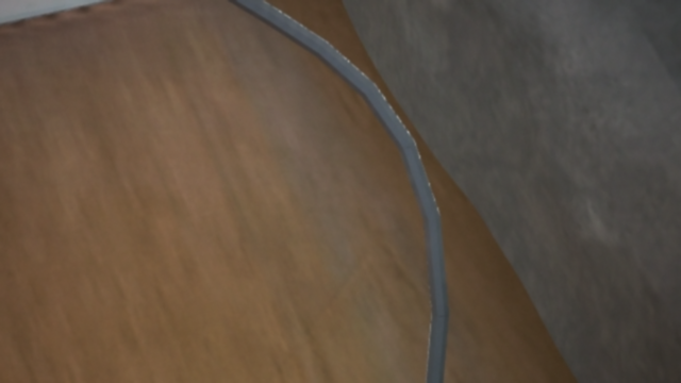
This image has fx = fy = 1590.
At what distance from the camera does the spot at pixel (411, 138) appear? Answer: Looks like 0.35 m.
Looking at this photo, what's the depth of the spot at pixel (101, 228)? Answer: It's roughly 1.77 m from the lens.
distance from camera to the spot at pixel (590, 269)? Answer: 1.28 m from the camera.
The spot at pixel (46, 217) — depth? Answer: 1.79 m or so.
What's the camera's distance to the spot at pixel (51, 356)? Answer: About 1.64 m.
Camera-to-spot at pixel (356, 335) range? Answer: 1.65 m from the camera.
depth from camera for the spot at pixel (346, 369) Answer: About 1.61 m from the camera.
